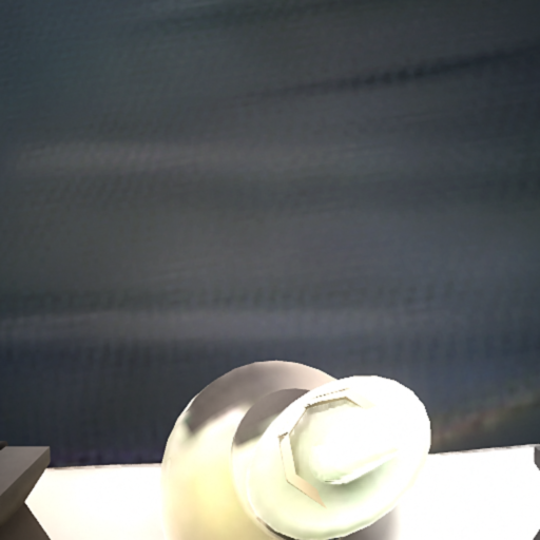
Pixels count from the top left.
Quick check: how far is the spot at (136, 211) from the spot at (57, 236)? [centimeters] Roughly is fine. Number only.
3

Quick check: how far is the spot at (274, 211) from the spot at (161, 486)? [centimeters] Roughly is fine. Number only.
13

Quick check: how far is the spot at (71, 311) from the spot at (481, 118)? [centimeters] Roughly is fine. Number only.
18

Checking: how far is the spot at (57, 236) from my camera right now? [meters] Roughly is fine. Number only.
0.24

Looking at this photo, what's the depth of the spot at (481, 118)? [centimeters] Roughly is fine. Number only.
26

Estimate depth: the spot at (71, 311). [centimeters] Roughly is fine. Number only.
23

